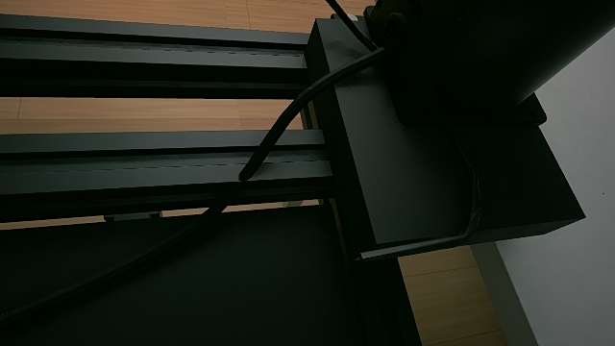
Operator: How far into the scene is point (417, 160), counting from the camera? Round it. Say it as you would aloud.
Robot: Seven inches.
Operator: In the actual world, point (599, 57) is how far from point (417, 160)? Round it. Say it as you would aloud.
Robot: Thirteen inches.
Operator: Is point (447, 72) or point (162, 101) the nearer one?
Robot: Point (447, 72).
Operator: Say how far point (553, 290) is from point (474, 30). Round it. Say it as you would aloud.
Robot: Seven inches.
Operator: What's the depth of point (553, 290) in this frame? Round it. Say it as you would aloud.
Robot: Nine inches.
Operator: Tell me: point (474, 30) or point (463, 274), which is nearer the camera?
Robot: Point (474, 30).
Operator: What is the depth value of point (599, 57)? Round it. Say it as you would aloud.
Robot: Fifteen inches.
